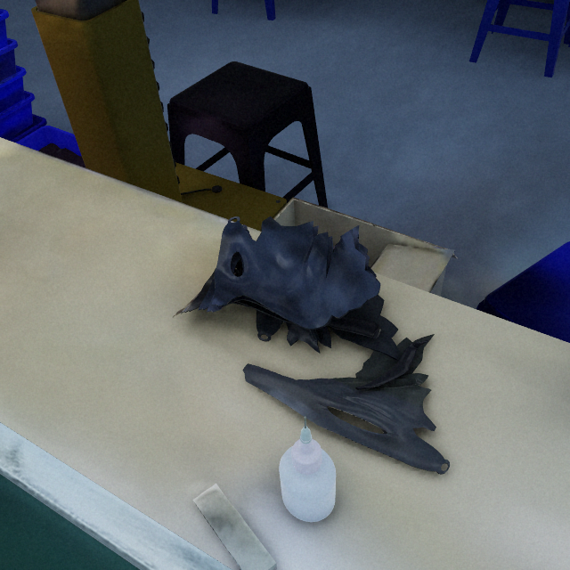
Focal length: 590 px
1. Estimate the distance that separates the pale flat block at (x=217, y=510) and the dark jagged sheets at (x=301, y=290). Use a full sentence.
The estimated distance from the dark jagged sheets at (x=301, y=290) to the pale flat block at (x=217, y=510) is 20.5 cm.
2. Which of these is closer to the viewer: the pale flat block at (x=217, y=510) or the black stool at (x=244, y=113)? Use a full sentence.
In the comparison between the pale flat block at (x=217, y=510) and the black stool at (x=244, y=113), the closer to the camera is the pale flat block.
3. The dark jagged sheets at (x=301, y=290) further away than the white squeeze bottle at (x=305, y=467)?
Yes.
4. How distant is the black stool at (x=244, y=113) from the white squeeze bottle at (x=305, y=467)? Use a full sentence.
The direct distance between the white squeeze bottle at (x=305, y=467) and the black stool at (x=244, y=113) works out to 122.0 cm.
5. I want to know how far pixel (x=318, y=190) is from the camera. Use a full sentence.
In this image, the depth of pixel (x=318, y=190) is roughly 180.8 cm.
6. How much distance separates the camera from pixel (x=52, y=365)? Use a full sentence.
The picture puts pixel (x=52, y=365) at a depth of 57.0 cm.
